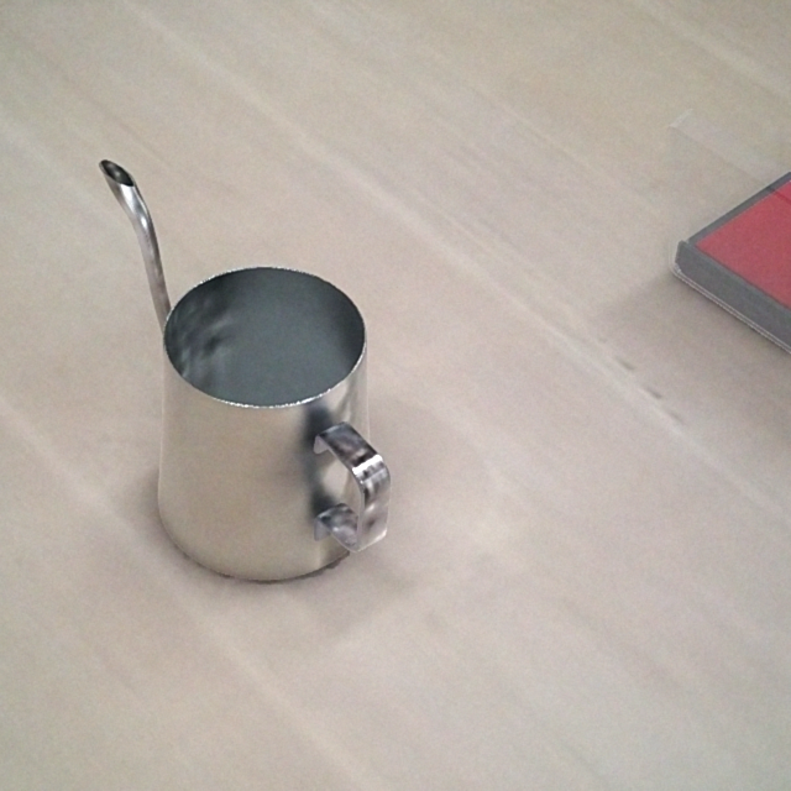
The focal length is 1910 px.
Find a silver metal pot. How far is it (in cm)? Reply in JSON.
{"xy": [284, 397], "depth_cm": 66.4}
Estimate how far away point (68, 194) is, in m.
0.76
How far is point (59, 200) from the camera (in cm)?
75.4
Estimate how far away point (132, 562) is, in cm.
62.9
